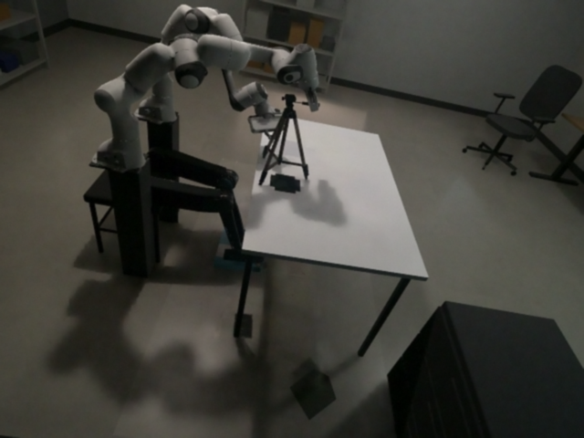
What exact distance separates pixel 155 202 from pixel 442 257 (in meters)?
2.109

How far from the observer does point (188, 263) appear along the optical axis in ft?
7.440

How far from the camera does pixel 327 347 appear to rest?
6.603ft

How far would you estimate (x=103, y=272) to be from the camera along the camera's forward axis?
209.4 centimetres

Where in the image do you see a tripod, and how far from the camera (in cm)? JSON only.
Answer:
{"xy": [288, 114], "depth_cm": 165.0}

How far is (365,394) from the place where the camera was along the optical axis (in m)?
1.850

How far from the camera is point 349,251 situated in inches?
60.38

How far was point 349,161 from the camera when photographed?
2.122m

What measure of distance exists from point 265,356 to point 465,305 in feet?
3.324

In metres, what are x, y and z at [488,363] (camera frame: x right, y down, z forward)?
(0.712, 0.524, 1.315)

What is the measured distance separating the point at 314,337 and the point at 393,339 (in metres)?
0.484

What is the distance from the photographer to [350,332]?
2.116 m

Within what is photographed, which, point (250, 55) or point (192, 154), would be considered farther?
point (192, 154)

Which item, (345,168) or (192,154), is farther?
(192,154)

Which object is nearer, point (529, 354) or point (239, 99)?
point (529, 354)

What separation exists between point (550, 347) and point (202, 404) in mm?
1489

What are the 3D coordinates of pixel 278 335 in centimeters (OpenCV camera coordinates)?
(-7.3, 64.4, 200.9)

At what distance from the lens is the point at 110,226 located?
7.775 ft
